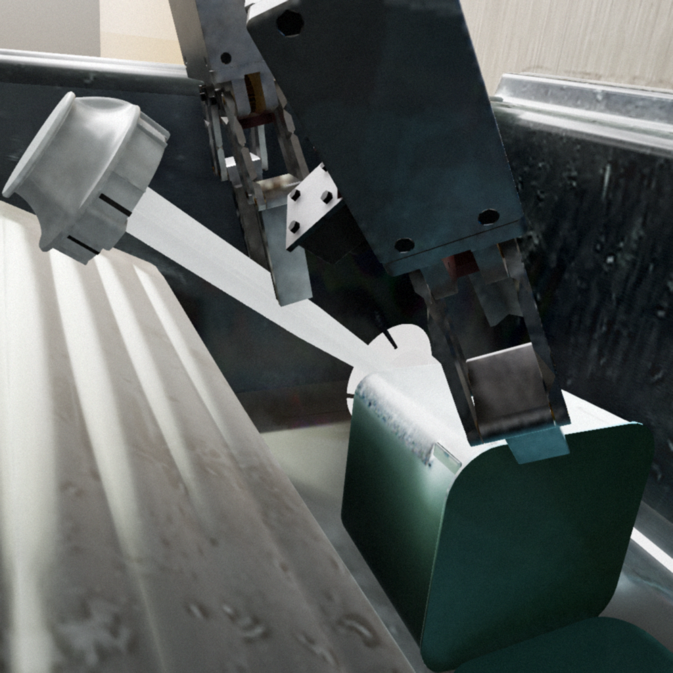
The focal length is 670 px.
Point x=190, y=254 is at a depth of 0.401 m.
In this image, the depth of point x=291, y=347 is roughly 0.526 m.
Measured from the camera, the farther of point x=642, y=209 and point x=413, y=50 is point x=642, y=209.
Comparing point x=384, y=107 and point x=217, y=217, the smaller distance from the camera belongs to point x=384, y=107.
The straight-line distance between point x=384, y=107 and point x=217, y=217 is 0.350 m.
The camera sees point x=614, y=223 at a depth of 0.460 m.
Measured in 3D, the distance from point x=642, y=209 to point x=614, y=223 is 0.023 m.
